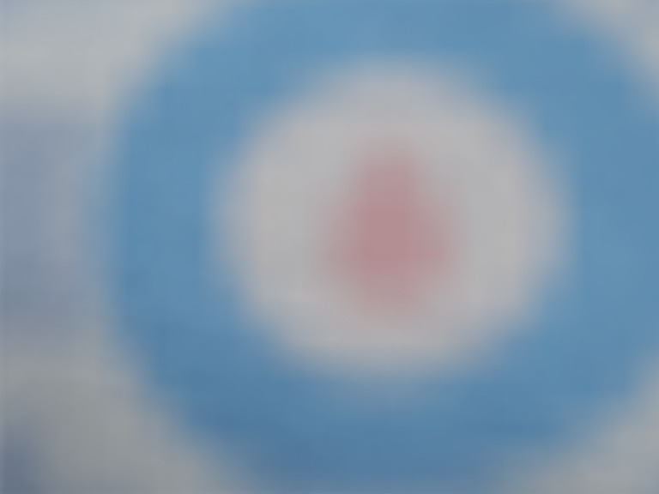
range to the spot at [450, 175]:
5 centimetres
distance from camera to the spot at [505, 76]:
5 centimetres
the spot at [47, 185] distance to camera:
5 centimetres
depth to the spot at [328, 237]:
5 centimetres
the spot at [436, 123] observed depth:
5 centimetres
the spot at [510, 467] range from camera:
5 centimetres
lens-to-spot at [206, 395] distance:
5 centimetres
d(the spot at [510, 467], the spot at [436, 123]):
3 centimetres
